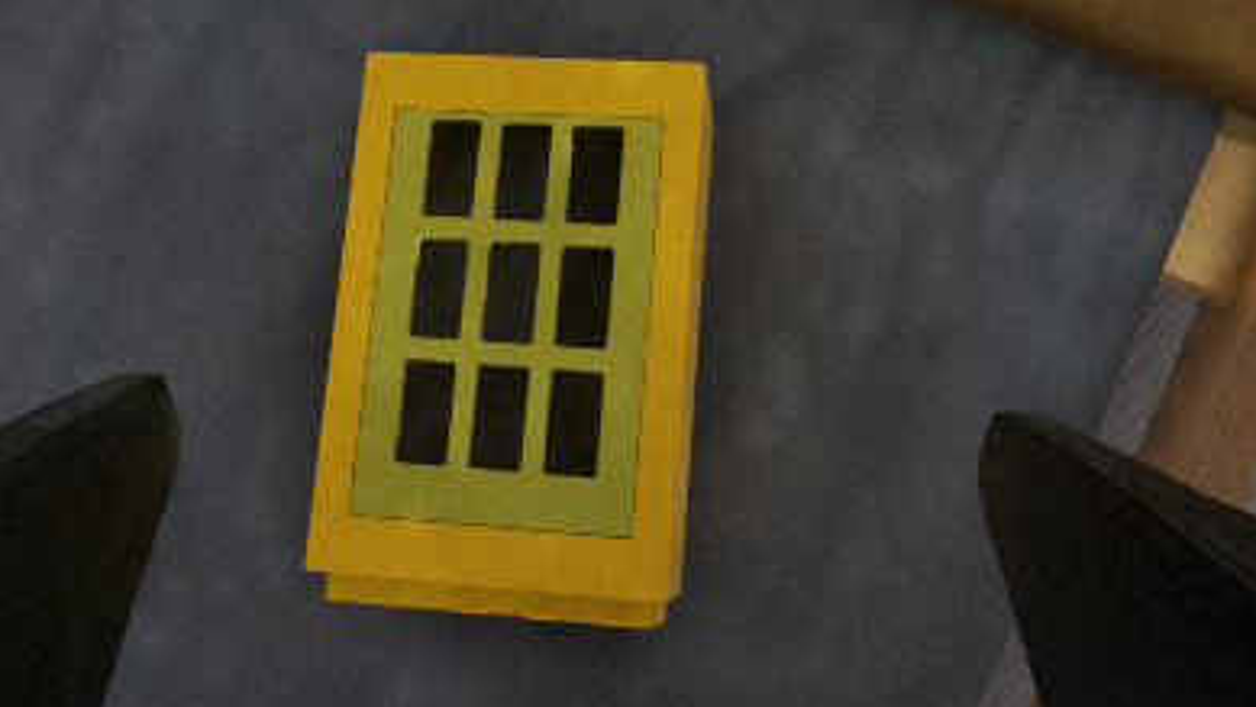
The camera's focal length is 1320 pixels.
Operator: Measure the width of the yellow toy block from the image. Use a full sentence.
Robot: From the image, the width of the yellow toy block is estimated at 6.5 centimeters.
Operator: Along the viewing direction, how far away is the yellow toy block? Use a full sentence.
Robot: Relative to the camera, the yellow toy block sits at a depth of 22.1 centimeters.
Operator: How long is the yellow toy block in actual size? Use a full sentence.
Robot: The maximum extent of the yellow toy block is roughly 9.9 centimeters.
